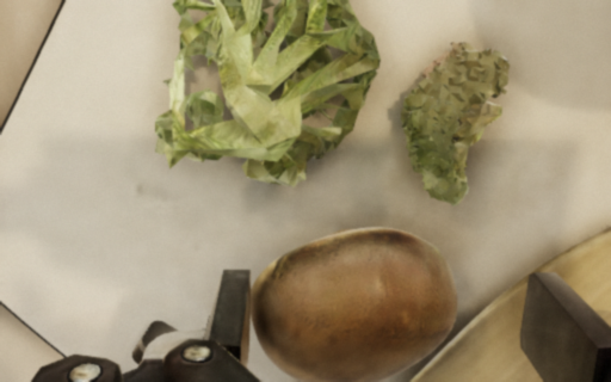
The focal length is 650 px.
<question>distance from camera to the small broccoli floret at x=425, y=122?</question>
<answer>15.4 centimeters.</answer>
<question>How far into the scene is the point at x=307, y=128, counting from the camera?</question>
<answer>16.6 centimeters.</answer>
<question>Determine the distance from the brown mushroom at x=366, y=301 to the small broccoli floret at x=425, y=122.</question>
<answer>4.4 centimeters.</answer>
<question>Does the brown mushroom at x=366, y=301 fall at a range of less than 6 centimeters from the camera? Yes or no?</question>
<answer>No.</answer>
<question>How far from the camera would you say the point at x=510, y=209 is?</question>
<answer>18.2 centimeters.</answer>
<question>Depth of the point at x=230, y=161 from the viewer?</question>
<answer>18.7 centimeters.</answer>
